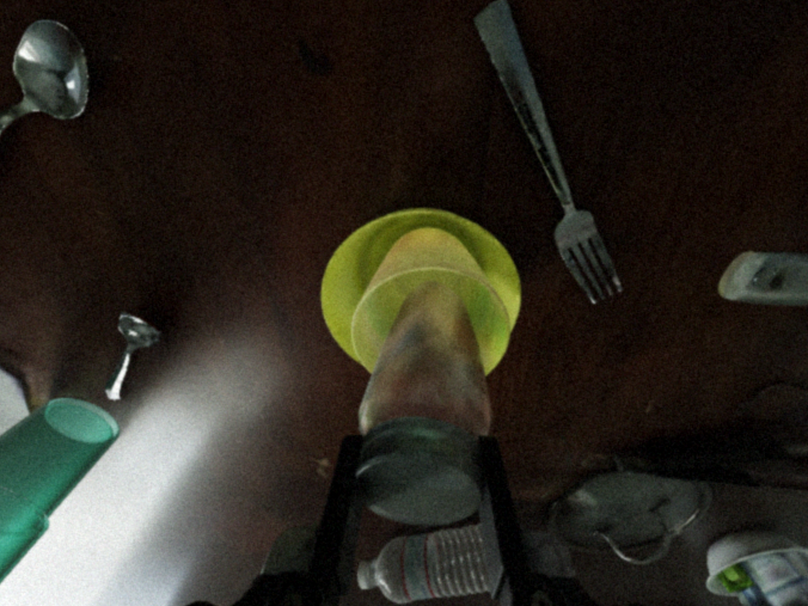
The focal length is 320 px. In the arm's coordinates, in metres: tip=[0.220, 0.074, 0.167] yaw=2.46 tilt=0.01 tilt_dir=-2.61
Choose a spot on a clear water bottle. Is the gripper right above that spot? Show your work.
Clear water bottle: pixel (426, 575)
Going straight down, the gripper lands at: (420, 310)
Gap right in the picture ~ 0.004 m
Gap up in the picture ~ -0.361 m
Picture right, in the arm's axes = (cos(yaw), sin(yaw)) = (cos(2.46), sin(2.46)) = (-0.777, 0.630)
Picture up, in the arm's axes = (-sin(yaw), cos(yaw)) = (-0.630, -0.777)
Move = gap right * picture right + gap up * picture up = 0.004 * (-0.777, 0.630) + (-0.361) * (-0.630, -0.777) = (0.224, 0.283) m
Goal = tip + move = (0.220, 0.074) + (0.224, 0.283) = (0.444, 0.357) m
Distance to move = sqrt(0.224**2 + 0.283**2) = 0.361 m
Lined up (within 0.02 m)? 0.361 >= 0.02, so no
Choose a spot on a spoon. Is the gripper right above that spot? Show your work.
Spoon: pixel (141, 338)
Going straight down, the gripper lands at: (420, 310)
Gap right in the picture ~ -0.229 m
Gap up in the picture ~ -0.056 m
Picture right, in the arm's axes = (cos(yaw), sin(yaw)) = (cos(2.46), sin(2.46)) = (-0.777, 0.630)
Picture up, in the arm's axes = (-sin(yaw), cos(yaw)) = (-0.630, -0.777)
Move = gap right * picture right + gap up * picture up = -0.229 * (-0.777, 0.630) + (-0.056) * (-0.630, -0.777) = (0.213, -0.101) m
Goal = tip + move = (0.220, 0.074) + (0.213, -0.101) = (0.433, -0.027) m
Distance to move = sqrt(0.213**2 + (-0.101)**2) = 0.236 m
Lined up (within 0.02 m)? 0.236 >= 0.02, so no
